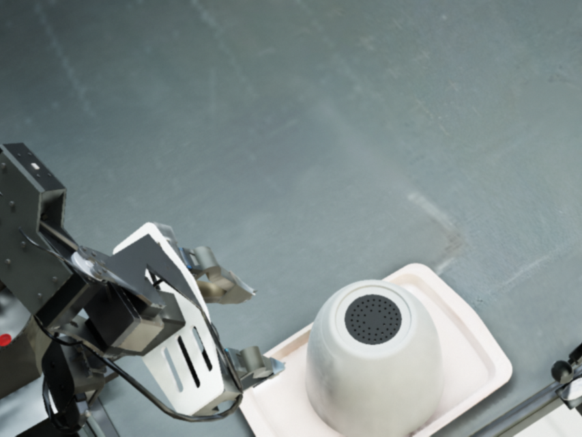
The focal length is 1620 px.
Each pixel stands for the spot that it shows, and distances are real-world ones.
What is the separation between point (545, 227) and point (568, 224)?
0.87 inches

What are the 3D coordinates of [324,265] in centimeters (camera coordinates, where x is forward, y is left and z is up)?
(152.4, -3.1, -4.4)

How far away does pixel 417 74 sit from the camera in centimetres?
163.8

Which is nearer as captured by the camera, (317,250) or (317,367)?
(317,367)

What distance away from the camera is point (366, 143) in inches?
62.82

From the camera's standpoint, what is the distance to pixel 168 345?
1.193 metres

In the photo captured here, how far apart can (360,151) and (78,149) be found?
0.918 feet

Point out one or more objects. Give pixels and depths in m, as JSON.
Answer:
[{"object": "container", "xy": [368, 379], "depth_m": 1.351}]

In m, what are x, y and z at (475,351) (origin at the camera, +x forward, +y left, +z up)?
(1.463, -0.167, -0.120)

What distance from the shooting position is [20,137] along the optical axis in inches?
63.82

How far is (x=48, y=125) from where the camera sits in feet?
5.338

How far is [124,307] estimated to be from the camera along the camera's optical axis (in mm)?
1116

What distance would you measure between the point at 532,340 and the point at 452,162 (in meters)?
0.206

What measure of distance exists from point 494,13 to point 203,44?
30.1cm

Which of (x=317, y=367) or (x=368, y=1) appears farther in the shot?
(x=368, y=1)

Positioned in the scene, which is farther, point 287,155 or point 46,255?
point 287,155

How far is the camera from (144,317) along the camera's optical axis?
1.121 m

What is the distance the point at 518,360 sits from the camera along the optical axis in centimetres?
146.0
